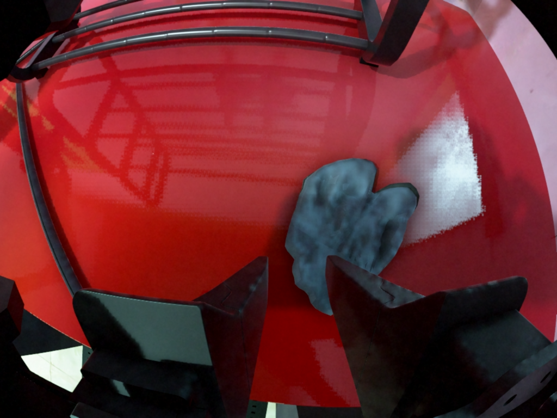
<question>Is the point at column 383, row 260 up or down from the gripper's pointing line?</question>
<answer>down</answer>
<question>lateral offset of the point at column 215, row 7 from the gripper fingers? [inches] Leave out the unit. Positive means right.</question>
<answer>-3.0</answer>
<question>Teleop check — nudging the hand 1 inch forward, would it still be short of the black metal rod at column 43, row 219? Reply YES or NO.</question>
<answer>YES</answer>
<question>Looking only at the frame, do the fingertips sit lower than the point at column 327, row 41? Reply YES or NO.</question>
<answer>YES</answer>
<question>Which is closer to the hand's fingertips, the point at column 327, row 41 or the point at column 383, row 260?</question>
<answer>point at column 383, row 260</answer>
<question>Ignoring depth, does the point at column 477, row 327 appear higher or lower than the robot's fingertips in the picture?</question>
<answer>lower</answer>
